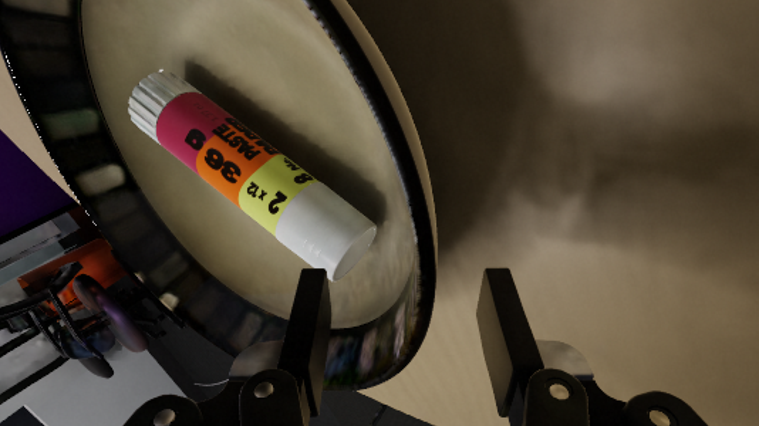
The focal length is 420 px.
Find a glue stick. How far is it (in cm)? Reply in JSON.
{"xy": [191, 118], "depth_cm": 16.8}
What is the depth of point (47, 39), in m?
0.17
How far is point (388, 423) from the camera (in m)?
1.93
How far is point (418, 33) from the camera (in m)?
0.14
